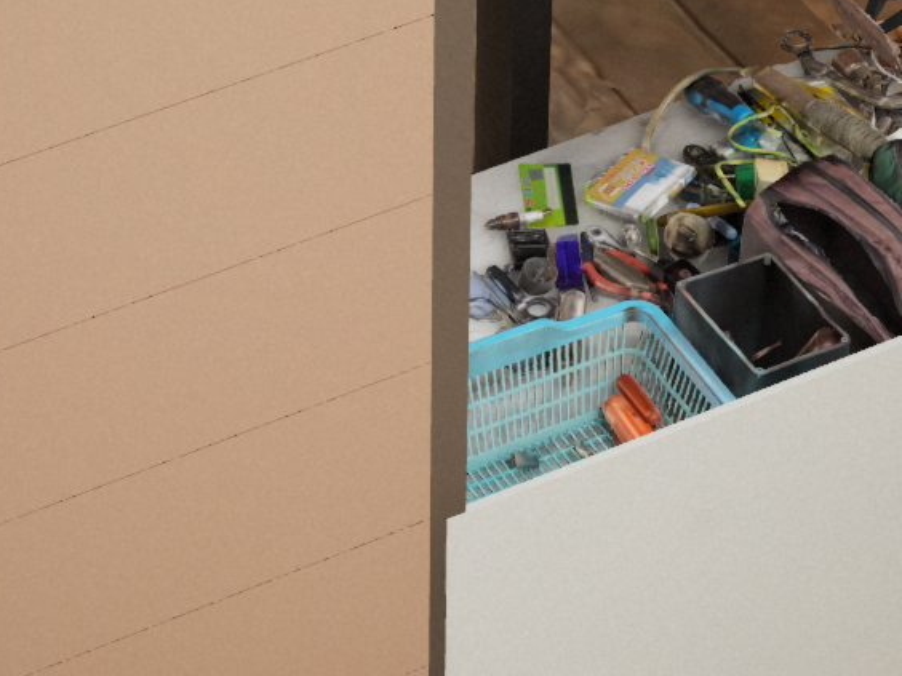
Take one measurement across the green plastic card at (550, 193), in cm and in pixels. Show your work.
Real size ≈ 5.0 cm
Endpoints: (523, 197), (573, 190)
Size in pixels = √((573 - 523)² + (197 - 190)²) = 50 px
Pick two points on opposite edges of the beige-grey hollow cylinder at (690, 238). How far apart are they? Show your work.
Real size ≈ 4.8 cm
Endpoints: (664, 231), (713, 244)
Size in pixels = √((713 - 664)² + (244 - 231)²) = 51 px
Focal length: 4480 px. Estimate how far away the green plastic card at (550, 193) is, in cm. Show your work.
Depth = focal length × real size / size in pixels = 4480 × 5.0 / 50 = 448.0 cm
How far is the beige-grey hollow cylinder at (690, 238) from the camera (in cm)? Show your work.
Depth = focal length × real size / size in pixels = 4480 × 4.8 / 51 = 421.6 cm
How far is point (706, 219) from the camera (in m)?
4.238
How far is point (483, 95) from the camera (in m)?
4.691
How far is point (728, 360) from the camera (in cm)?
393.5
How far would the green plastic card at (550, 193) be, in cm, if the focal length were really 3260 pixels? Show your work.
Depth = focal length × real size / size in pixels = 3260 × 5.0 / 50 = 326.0 cm
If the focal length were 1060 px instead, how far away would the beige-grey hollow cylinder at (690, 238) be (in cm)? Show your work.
Depth = focal length × real size / size in pixels = 1060 × 4.8 / 51 = 99.8 cm
